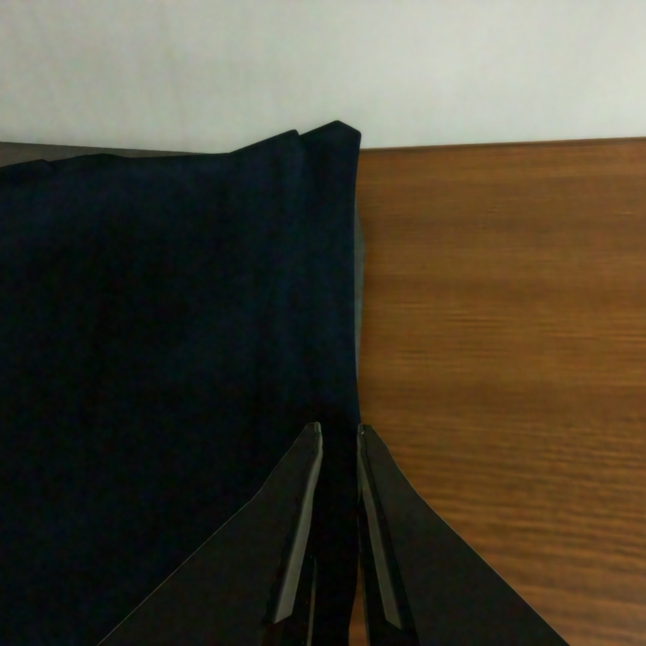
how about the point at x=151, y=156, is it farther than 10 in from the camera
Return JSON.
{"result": false}

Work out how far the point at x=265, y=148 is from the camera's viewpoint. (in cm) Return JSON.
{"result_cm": 18.1}

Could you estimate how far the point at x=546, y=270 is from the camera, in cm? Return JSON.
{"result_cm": 16.0}

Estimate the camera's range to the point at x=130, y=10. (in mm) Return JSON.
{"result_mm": 165}

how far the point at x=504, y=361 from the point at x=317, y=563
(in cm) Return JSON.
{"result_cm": 10.5}

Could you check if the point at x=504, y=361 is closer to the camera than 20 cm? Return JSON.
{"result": true}

